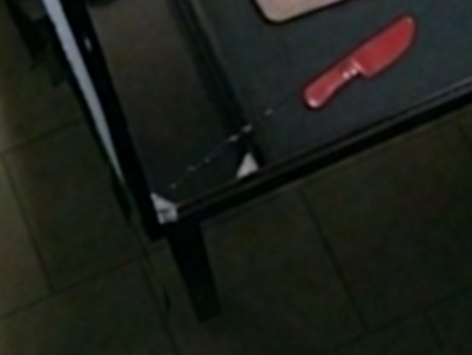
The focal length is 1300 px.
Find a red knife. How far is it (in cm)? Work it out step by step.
Pixel: (400, 37)
Edges: (306, 101), (413, 29)
Apparent size = √((413 − 306)² + (101 − 29)²) = 129 px
Actual size ≈ 19.0 cm
Depth = focal length × actual size / apparent size = 1300 × 19.0 / 129 = 191.5 cm
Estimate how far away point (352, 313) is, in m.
2.469
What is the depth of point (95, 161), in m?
2.632
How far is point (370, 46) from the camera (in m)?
1.871
